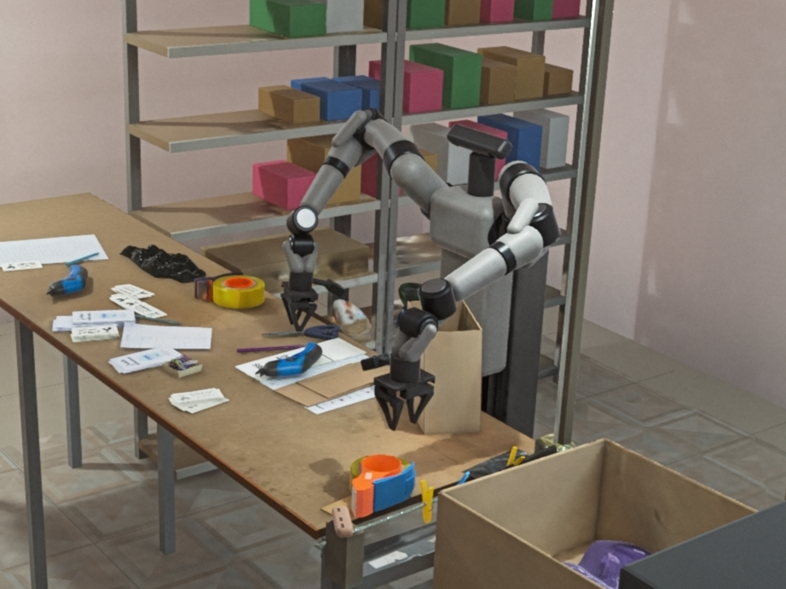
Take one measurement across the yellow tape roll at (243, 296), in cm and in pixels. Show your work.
Physical span ~ 18.2 cm
Edges: (194, 290), (264, 290)
Span in pixels = 264 - 194 = 70 px
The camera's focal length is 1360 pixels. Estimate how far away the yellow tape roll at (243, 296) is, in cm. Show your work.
Depth = focal length * physical span / span in pixels = 1360 * 18.2 / 70 = 353.6 cm
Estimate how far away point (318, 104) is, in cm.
435.4
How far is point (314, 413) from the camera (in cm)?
287.3
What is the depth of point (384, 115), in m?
4.465
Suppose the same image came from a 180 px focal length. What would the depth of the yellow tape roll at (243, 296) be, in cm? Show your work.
Depth = focal length * physical span / span in pixels = 180 * 18.2 / 70 = 46.8 cm
